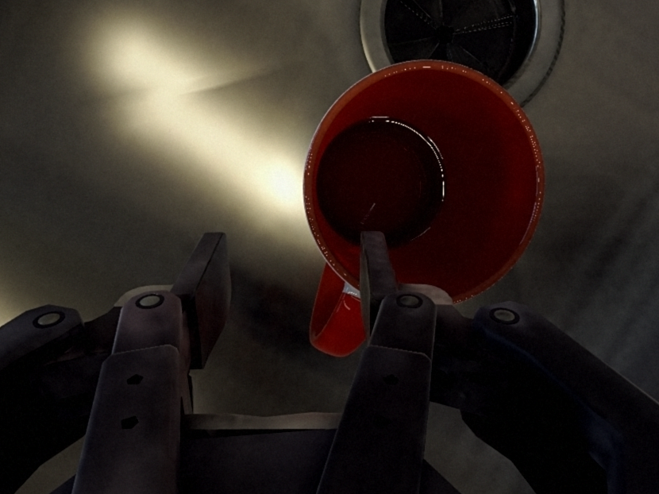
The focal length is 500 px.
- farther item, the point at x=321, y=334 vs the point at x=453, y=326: The point at x=321, y=334
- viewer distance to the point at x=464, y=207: 9.2 inches
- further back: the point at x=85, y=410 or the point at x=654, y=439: The point at x=85, y=410
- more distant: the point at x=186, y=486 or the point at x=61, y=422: The point at x=61, y=422
